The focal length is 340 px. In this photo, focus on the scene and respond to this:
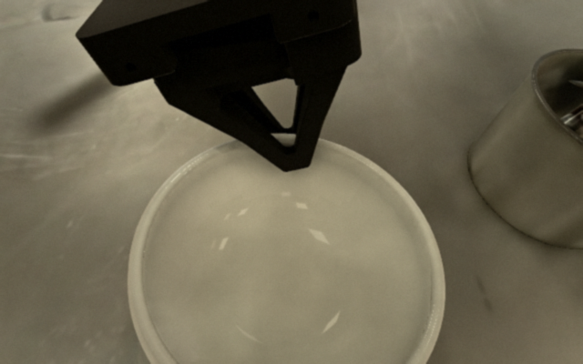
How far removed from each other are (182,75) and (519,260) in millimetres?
318

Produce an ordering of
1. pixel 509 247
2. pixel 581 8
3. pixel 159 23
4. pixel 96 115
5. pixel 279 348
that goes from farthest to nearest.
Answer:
1. pixel 581 8
2. pixel 96 115
3. pixel 509 247
4. pixel 279 348
5. pixel 159 23

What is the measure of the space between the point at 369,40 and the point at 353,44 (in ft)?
1.381

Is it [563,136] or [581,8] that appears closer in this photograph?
[563,136]

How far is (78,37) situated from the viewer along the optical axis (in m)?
0.076

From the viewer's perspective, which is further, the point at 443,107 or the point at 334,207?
the point at 443,107

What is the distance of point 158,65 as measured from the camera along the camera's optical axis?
81mm

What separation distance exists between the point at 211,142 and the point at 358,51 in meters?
0.258

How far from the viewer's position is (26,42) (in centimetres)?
38.1

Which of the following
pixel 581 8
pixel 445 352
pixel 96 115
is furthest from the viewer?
pixel 581 8

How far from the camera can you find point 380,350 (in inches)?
5.24

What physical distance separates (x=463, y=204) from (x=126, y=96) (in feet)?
1.176

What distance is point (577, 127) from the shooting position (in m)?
0.295

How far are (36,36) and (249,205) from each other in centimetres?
38.9

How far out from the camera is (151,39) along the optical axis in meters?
0.076

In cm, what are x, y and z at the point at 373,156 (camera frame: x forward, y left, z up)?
(34.5, -8.5, 2.7)

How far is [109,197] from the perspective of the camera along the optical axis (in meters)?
0.283

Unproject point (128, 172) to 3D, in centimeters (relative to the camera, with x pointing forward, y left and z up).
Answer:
(30.0, 14.5, 0.9)

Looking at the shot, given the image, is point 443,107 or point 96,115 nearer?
point 96,115

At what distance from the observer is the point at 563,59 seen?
0.311 m

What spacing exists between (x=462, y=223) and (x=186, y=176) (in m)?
0.265

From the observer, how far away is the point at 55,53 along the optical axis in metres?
0.377

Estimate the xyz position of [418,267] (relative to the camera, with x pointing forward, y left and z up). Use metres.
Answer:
(0.146, -0.055, -0.037)
